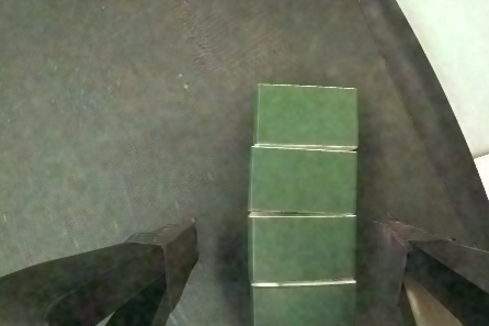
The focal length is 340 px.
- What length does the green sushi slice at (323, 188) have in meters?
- 0.035 m
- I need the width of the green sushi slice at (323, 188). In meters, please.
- 0.021 m
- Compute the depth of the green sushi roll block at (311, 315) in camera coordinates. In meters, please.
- 0.108 m
